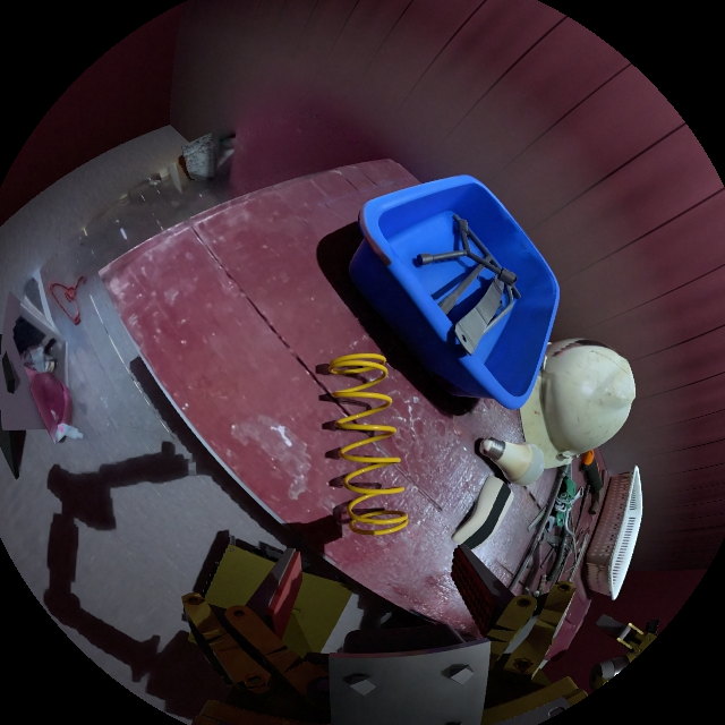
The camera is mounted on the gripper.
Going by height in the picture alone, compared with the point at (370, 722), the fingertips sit higher.
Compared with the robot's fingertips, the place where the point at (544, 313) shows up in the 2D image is higher.
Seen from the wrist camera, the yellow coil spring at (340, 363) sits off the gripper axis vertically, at 4.9in up.
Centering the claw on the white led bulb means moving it 7.5in to the right and 0.4in up.
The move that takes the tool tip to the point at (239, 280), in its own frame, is 5.1in to the left, 8.2in up and 3.3in forward.
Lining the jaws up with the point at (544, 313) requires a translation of 10.6in to the right and 8.6in up.
